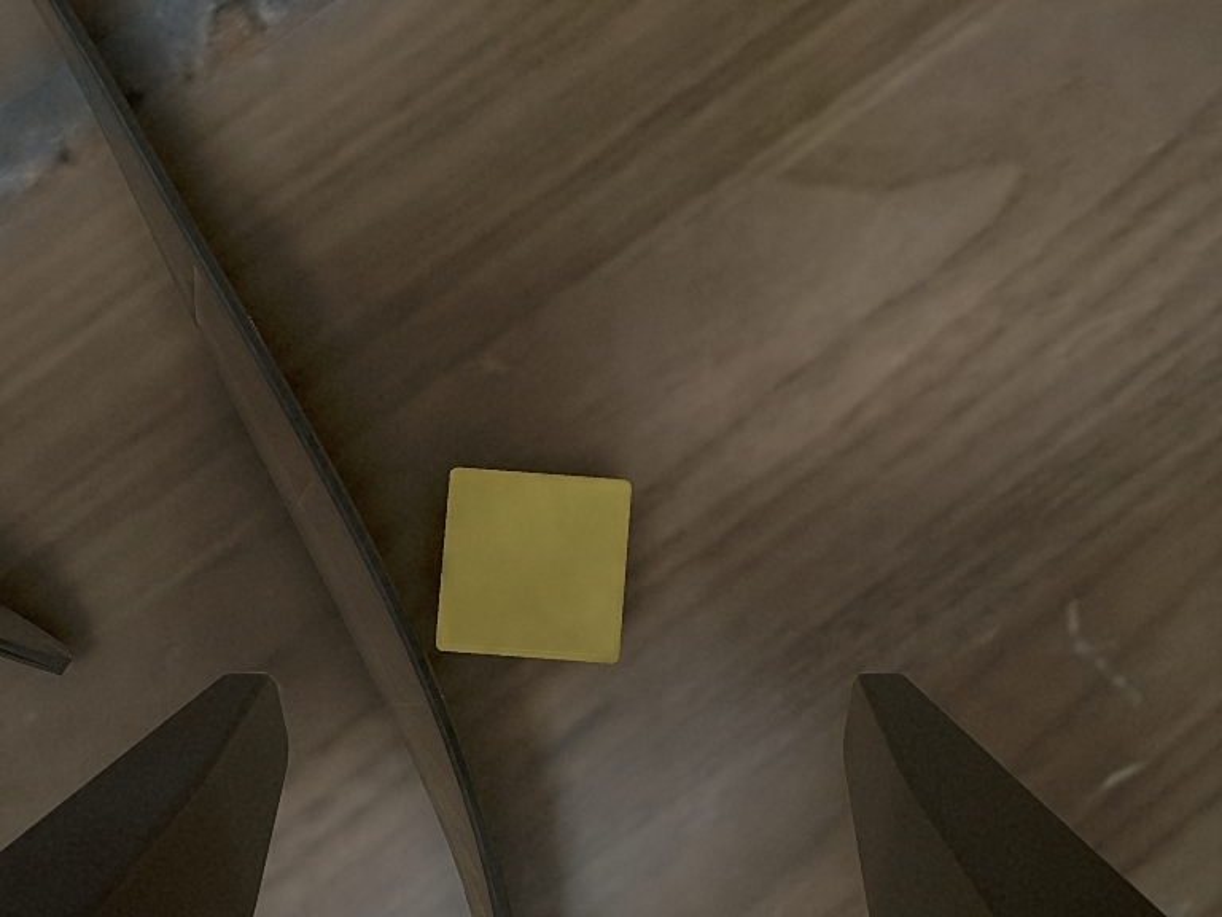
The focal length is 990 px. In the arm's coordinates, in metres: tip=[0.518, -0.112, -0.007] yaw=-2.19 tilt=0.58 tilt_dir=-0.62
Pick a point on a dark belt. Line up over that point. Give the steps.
Dark belt: pixel (384, 639)
Spot straight below the gripper: (579, 654)
Offset right in the image: about -0.029 m
Offset up in the image: about 0.001 m
Image right, in the arm's axes = (cos(yaw), sin(yaw)) = (cos(-2.19), sin(-2.19)) = (-0.580, -0.814)
Image up, in the arm's axes = (-sin(yaw), cos(yaw)) = (0.814, -0.580)
Move = offset right * image right + offset up * image up = -0.029 * (-0.580, -0.814) + 0.001 * (0.814, -0.580) = (0.018, 0.023) m
Goal = tip + move = (0.518, -0.112) + (0.018, 0.023) = (0.536, -0.089) m
Length of the move = sqrt(0.018^2 + 0.023^2) = 0.029 m
Lined up to begin with (within 0.02 m)? 0.029 >= 0.02, so no
